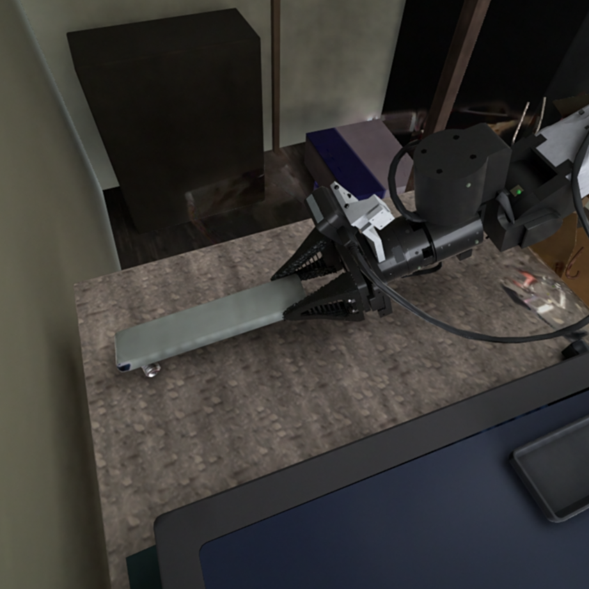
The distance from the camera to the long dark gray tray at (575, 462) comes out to 30.9 centimetres.
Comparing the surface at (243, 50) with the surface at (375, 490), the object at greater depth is the surface at (243, 50).
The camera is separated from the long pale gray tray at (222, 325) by 41.5 centimetres.
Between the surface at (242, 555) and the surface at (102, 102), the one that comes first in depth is the surface at (242, 555).
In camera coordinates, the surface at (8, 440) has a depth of 38.4 centimetres.
